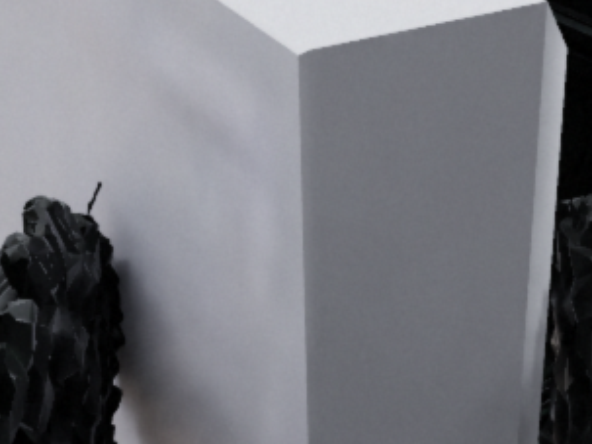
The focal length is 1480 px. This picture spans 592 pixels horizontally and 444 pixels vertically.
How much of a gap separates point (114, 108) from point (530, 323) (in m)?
0.031

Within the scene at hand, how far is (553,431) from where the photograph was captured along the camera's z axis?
104 mm

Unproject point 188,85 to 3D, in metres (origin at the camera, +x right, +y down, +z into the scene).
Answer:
(-0.006, -0.008, 0.088)

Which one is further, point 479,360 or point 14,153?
point 14,153

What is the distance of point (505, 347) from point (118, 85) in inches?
1.21

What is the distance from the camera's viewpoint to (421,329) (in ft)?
0.281

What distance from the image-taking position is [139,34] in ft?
0.304

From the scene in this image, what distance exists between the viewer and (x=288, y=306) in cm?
8.3

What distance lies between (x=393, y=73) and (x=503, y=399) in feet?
0.081

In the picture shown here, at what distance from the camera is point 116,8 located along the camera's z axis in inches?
3.74

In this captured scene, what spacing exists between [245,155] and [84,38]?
24 mm

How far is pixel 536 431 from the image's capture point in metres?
0.103

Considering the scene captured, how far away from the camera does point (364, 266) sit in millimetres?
82

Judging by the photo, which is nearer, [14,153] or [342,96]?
[342,96]

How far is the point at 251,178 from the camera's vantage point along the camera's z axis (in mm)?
83

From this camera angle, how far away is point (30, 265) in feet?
0.285

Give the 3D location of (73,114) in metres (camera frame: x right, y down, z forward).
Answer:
(-0.016, -0.008, 0.108)

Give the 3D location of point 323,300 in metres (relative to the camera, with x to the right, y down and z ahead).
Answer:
(0.001, 0.004, 0.081)
